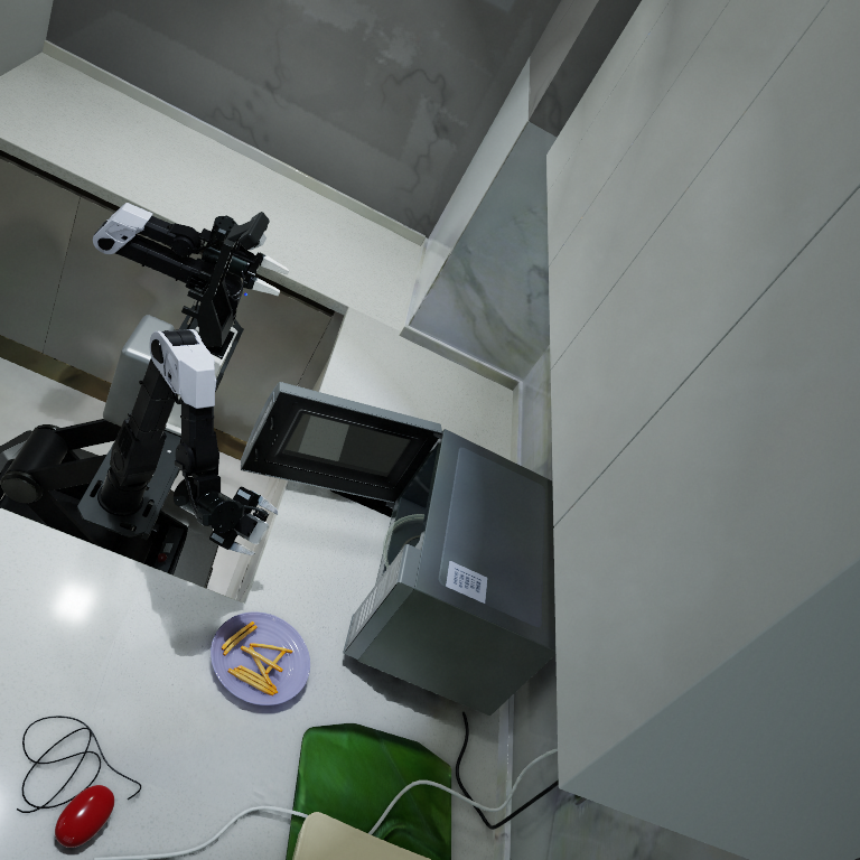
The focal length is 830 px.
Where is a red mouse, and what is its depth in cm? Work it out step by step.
Position in the image: (69, 832)
Edge pixels: (70, 801), (99, 830)
Size in the image = sqrt((99 - 70)^2 + (830 - 801)^2) = 41 px
Physical size: about 6.2 cm
Depth = focal length * physical size / size in the image = 830 * 6.2 / 41 = 125.5 cm
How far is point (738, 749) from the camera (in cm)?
77.7
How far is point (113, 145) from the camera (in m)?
2.61
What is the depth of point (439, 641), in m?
1.61
